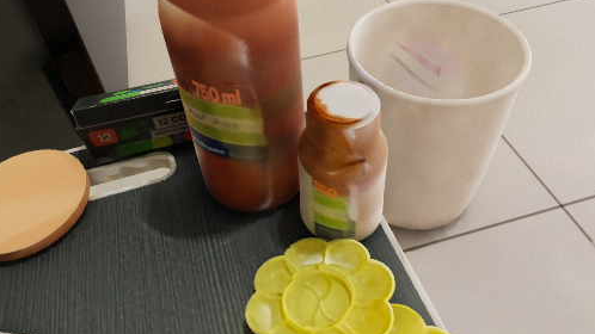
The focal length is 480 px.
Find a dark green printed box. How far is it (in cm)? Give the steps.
Location: (147, 123)
Endpoints: (123, 89), (138, 154)
Size in the image = sqrt((138 - 123)^2 + (154 - 89)^2) = 67 px
True size: about 5.2 cm
Distance = focal length * true size / size in the image = 480 * 5.2 / 67 = 37.3 cm
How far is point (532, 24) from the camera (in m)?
0.880
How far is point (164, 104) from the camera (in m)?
0.342
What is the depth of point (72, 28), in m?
0.527
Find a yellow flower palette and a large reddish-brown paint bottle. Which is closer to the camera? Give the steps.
Yellow flower palette: pixel (292, 296), depth: about 27.5 cm
Large reddish-brown paint bottle: pixel (241, 63), depth: about 23.6 cm
Compare the depths: 23.6 < 27.5
Closer to the camera: large reddish-brown paint bottle
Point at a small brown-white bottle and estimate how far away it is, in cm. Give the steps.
Location: (335, 165)
Endpoints: (297, 161), (387, 161)
Size in the image = 387 - 297 = 90 px
True size: about 5.0 cm
Distance = focal length * true size / size in the image = 480 * 5.0 / 90 = 26.7 cm
